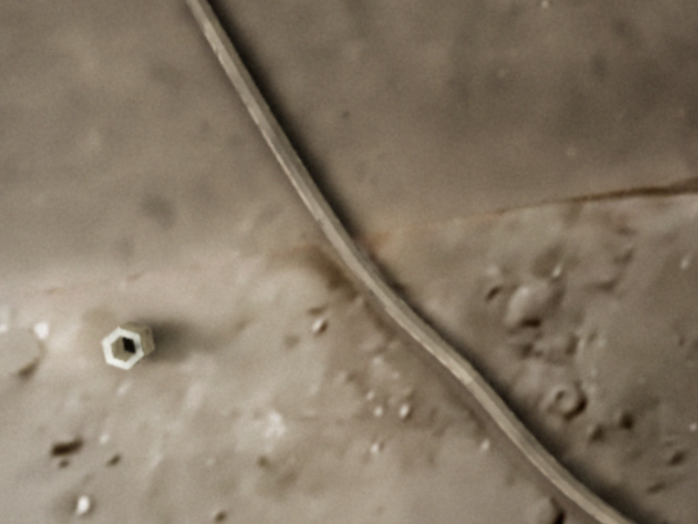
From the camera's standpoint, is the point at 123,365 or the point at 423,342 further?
the point at 423,342

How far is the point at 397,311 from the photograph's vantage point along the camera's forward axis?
311 mm

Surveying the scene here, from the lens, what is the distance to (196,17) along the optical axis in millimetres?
298

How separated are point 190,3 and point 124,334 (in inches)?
7.07

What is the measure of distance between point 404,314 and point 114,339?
155mm

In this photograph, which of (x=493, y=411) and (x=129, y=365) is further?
(x=493, y=411)

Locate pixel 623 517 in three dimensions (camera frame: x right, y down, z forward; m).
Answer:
(0.151, 0.141, 0.325)

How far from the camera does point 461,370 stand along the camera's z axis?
315 millimetres

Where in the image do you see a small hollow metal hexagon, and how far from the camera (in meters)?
(124,360), 0.282 meters

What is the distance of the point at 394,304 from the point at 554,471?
4.97 inches

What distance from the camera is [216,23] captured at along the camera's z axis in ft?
0.975

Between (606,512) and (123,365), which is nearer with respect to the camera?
(123,365)

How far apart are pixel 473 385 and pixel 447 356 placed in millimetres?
22

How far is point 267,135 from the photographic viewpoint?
0.302 metres

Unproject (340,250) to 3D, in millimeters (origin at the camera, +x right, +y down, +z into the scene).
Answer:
(-5, -6, 308)

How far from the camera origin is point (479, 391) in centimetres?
31.6

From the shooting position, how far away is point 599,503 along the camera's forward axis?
0.321 meters

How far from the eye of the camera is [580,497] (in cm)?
31.9

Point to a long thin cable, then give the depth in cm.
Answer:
(363, 270), 30.7 cm
